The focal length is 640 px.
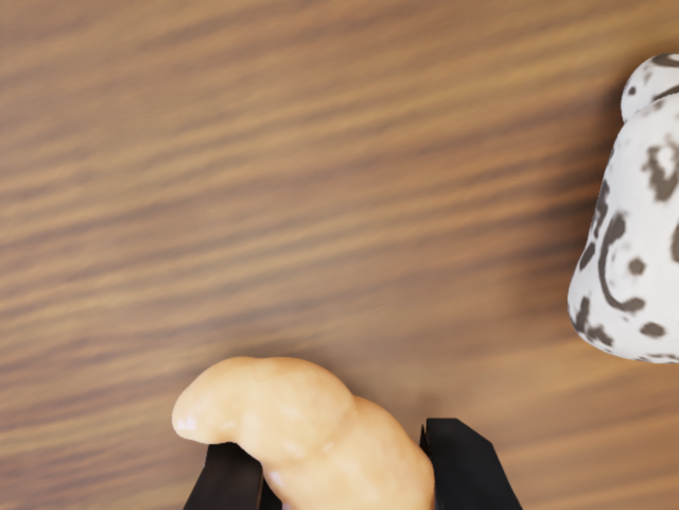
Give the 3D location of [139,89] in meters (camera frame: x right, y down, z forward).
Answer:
(-0.036, -0.030, 0.117)

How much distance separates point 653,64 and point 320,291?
0.075 metres

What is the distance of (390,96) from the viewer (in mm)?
117

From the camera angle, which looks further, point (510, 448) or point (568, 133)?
point (510, 448)

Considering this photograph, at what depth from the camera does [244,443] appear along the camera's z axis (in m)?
0.112

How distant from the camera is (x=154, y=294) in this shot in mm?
138

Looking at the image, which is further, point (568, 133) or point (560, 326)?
point (560, 326)

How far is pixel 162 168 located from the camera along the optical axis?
0.124 m

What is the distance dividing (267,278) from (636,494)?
11.3cm

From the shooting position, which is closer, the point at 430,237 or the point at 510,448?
the point at 430,237

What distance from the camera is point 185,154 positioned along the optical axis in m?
0.122

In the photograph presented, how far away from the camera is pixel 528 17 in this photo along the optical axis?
0.111 metres

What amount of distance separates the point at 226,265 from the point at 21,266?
4.3 centimetres

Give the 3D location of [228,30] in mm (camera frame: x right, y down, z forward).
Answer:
(-19, -39, 112)

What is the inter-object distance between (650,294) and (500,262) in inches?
1.65

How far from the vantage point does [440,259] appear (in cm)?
13.4

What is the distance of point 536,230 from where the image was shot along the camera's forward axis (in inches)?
5.13
